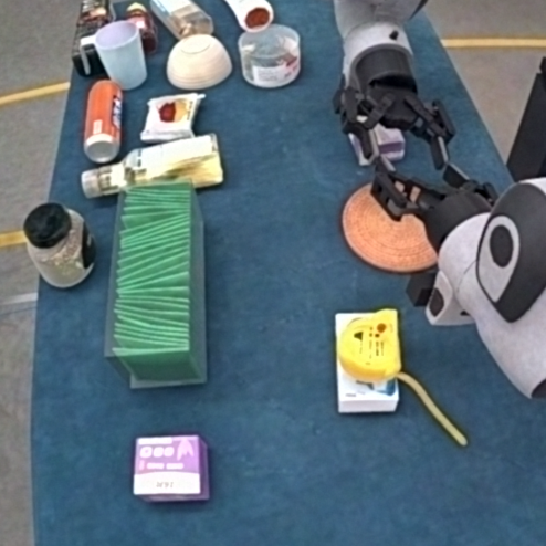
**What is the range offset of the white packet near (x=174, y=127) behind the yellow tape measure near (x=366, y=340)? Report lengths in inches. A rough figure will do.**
Roughly 10 inches.

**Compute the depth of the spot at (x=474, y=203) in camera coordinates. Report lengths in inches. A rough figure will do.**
Roughly 21 inches.

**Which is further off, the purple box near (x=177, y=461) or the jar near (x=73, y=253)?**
The jar.

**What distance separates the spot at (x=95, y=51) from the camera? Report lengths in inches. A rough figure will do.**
Roughly 38 inches.

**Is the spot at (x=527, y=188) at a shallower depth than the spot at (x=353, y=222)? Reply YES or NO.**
YES.

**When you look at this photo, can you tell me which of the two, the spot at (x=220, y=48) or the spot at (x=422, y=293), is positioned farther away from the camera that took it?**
The spot at (x=220, y=48).

